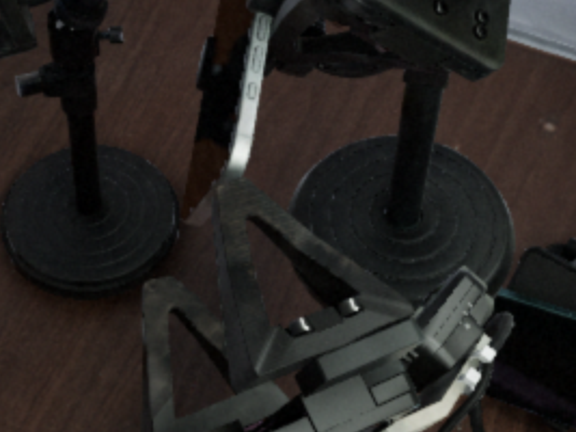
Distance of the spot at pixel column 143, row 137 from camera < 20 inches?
nope
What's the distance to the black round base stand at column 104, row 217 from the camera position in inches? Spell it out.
thirty-three inches
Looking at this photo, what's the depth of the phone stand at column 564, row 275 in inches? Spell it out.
twenty-nine inches
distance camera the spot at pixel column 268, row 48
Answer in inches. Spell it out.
twenty-one inches
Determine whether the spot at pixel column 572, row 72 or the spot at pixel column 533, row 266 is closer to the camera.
the spot at pixel column 533, row 266
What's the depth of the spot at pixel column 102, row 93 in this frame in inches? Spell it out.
thirty-six inches
